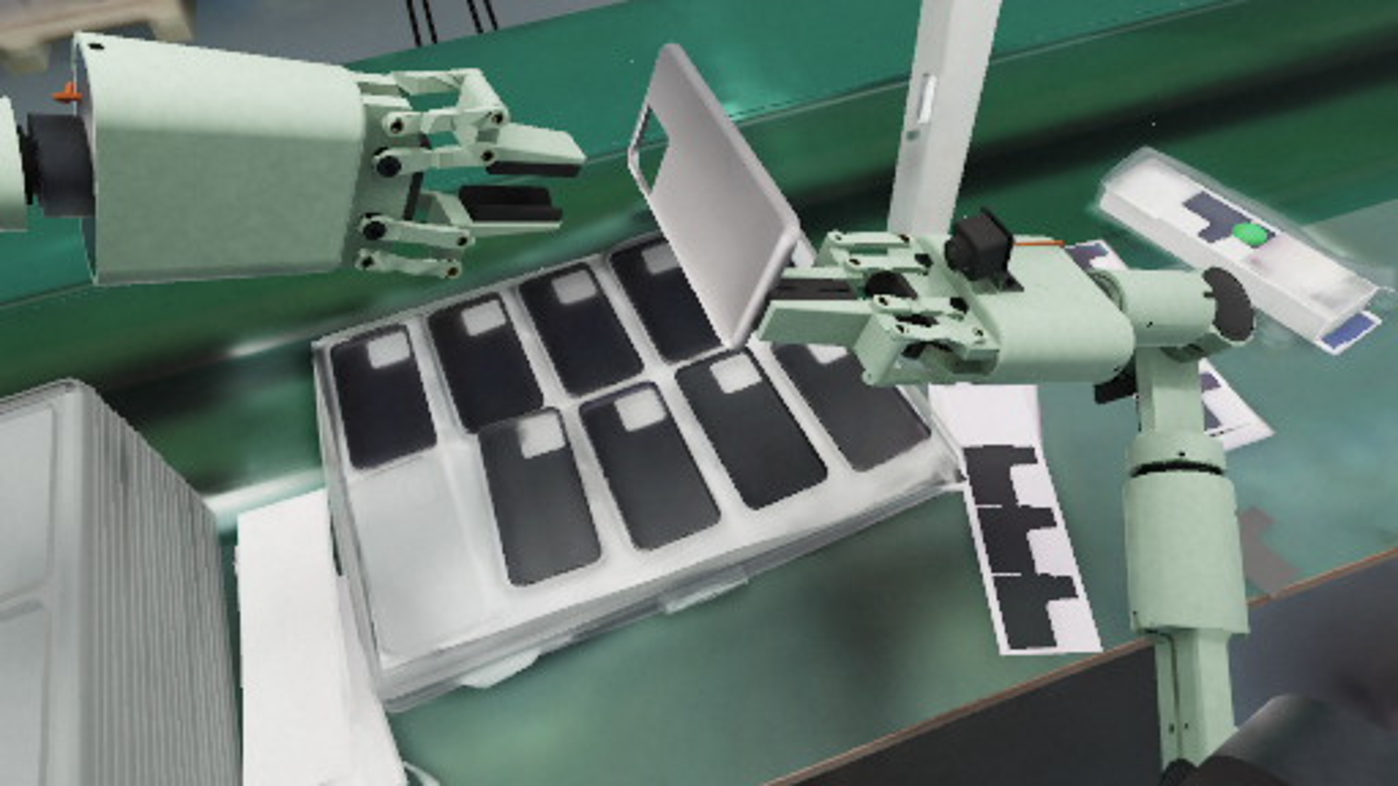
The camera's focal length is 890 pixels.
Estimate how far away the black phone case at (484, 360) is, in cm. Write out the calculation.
Real size ≈ 8.1 cm
Edge pixels: (445, 376), (522, 346)
Size in pixels = √((522 − 445)² + (376 − 346)²) = 83 px
Distance = focal length × real size / size in pixels = 890 × 8.1 / 83 = 86.9 cm
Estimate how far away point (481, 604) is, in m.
0.724
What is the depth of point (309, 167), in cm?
35.8
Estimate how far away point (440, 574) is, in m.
0.743
